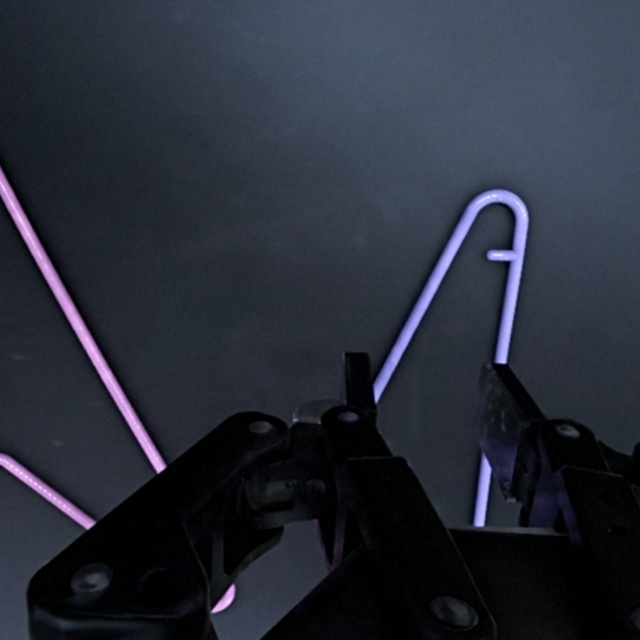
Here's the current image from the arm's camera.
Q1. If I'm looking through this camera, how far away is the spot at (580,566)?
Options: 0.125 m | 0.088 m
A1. 0.088 m

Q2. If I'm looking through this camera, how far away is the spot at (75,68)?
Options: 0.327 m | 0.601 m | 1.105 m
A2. 0.327 m

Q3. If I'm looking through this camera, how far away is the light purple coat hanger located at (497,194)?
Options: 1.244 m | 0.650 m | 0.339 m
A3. 0.339 m

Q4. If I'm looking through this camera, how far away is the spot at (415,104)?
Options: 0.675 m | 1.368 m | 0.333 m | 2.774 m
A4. 0.333 m

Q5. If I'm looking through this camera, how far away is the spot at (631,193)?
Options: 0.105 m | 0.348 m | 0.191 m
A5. 0.348 m

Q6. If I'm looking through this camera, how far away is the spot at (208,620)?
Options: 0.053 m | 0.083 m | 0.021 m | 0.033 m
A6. 0.083 m

